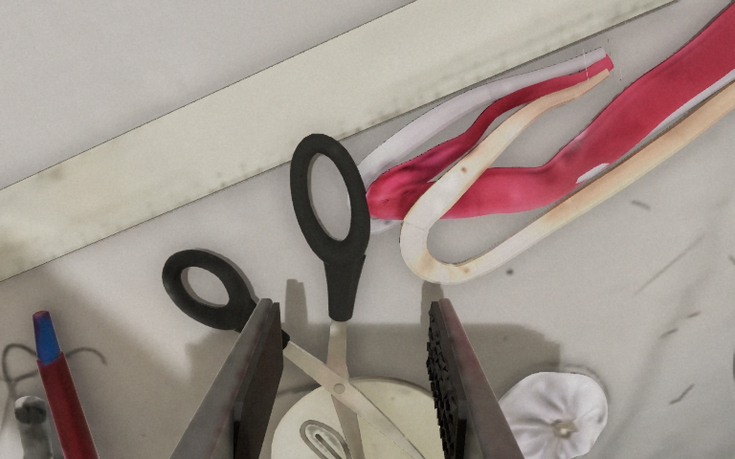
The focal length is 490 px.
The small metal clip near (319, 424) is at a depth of 9 in.
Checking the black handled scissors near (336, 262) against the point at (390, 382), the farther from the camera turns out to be the point at (390, 382).
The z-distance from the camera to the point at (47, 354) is 8 in.
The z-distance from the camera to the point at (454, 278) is 8 in.
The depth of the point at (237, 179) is 7 in.
